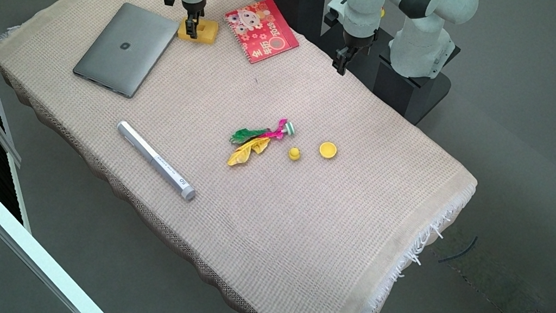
<question>From the camera, how far is the grey laptop at (134, 55)? Use cm. Digits only.</question>
<answer>212</answer>
<question>How far away does the red calendar at (258, 41) sit from the point where this was shot? Use cm. Digits only.</question>
<answer>216</answer>
<question>Find the depth of the long silver tube at (181, 188). Use cm. Digits only.</question>
<answer>188</answer>
